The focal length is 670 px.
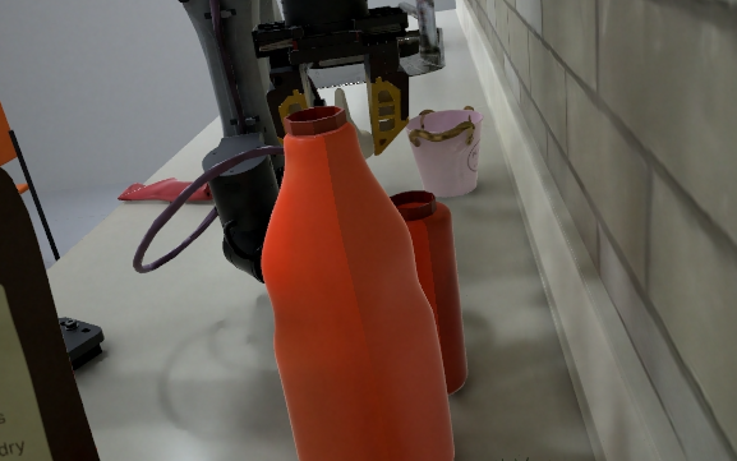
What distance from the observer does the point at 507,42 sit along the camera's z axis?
916 mm

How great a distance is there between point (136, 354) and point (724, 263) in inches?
20.75

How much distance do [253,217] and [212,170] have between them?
0.069 metres

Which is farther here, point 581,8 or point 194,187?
point 194,187

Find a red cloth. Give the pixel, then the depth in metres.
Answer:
(160,190), 1.019 metres

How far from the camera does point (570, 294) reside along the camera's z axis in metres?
0.498

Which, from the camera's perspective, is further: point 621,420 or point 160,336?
point 160,336

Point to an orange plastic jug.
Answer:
(326, 203)

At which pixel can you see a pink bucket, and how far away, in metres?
[448,132], 0.799 metres

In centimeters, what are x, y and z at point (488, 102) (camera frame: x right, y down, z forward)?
(22.5, -24.0, 126.7)

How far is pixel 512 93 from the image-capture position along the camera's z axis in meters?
0.914

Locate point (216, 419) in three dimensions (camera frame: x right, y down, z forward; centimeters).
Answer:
(-11.6, 14.5, 51.5)

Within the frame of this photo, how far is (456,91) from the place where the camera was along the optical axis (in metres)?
1.394

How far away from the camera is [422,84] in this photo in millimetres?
1500

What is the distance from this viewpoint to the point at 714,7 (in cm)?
21.3

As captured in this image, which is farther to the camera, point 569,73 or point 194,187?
point 194,187

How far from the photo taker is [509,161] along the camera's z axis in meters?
0.945

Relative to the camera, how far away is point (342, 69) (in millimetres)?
1920

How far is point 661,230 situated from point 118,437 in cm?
41.7

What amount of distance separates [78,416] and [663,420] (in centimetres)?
26.3
